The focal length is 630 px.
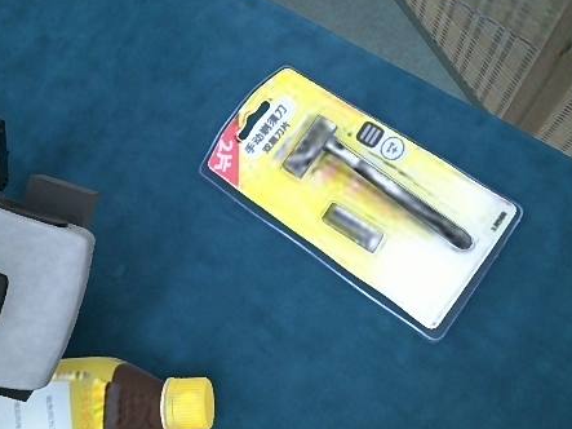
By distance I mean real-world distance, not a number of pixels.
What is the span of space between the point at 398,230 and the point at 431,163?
0.051m

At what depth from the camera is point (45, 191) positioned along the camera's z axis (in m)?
0.248

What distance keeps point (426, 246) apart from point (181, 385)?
0.174m

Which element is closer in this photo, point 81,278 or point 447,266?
point 81,278

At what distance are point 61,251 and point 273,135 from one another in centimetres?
22.8

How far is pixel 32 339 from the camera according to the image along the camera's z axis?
0.226m

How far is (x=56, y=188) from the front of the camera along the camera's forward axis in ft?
0.814

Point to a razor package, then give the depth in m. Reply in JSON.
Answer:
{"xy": [292, 154], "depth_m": 0.410}

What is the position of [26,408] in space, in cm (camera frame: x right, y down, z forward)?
(-14.4, 10.8, 33.9)

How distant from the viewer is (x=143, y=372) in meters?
0.367

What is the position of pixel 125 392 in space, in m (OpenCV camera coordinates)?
(-0.090, 0.100, 0.346)

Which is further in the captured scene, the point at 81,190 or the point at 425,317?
the point at 425,317

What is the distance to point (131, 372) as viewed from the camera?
35.7 centimetres

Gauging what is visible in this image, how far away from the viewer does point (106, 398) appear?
34.1 cm

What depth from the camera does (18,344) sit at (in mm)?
224

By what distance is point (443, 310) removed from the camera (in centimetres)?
39.0

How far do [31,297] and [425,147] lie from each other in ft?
0.918

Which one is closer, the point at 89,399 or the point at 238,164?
the point at 89,399
